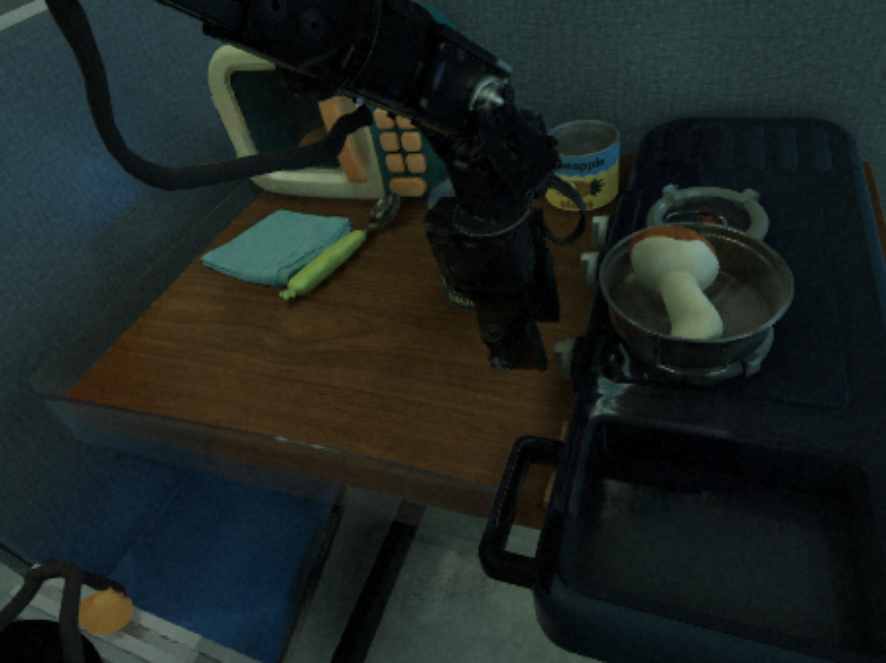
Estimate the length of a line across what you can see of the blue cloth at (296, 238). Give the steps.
Physical size ≈ 11.2 cm
Edge pixels: (232, 277), (333, 216)
Apparent size = sqrt((333 - 232)^2 + (277 - 216)^2) = 118 px
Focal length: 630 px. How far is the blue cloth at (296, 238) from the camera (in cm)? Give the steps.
Distance from the camera = focal length * physical size / apparent size = 630 * 11.2 / 118 = 59.8 cm
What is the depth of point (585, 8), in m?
0.553
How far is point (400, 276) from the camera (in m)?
0.536
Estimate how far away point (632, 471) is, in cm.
34.7
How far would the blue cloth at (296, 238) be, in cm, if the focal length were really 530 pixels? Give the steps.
Distance from the camera = focal length * physical size / apparent size = 530 * 11.2 / 118 = 50.3 cm
